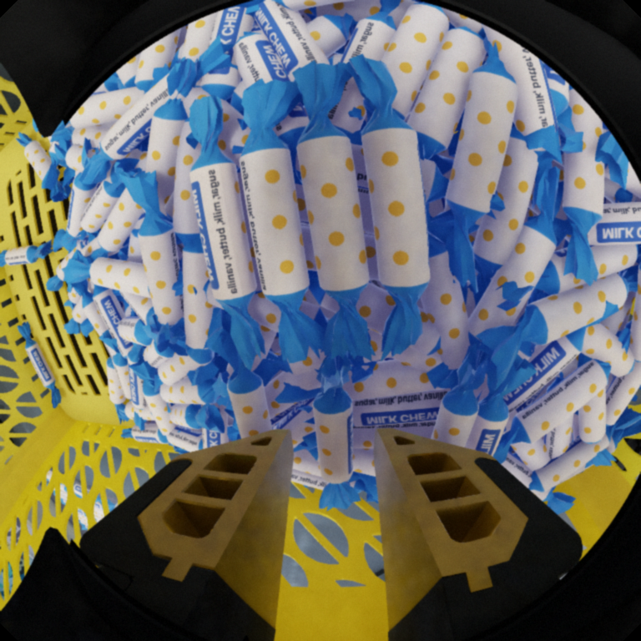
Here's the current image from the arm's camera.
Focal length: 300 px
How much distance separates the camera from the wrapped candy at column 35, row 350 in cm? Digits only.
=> 16.1
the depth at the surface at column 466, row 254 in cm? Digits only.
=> 6.8
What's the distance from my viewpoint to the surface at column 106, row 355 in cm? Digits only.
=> 16.6
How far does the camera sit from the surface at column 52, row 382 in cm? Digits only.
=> 17.2
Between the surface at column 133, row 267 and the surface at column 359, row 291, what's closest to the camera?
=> surface at column 359, row 291
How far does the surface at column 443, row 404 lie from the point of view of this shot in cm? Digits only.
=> 8.3
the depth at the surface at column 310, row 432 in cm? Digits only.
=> 10.9
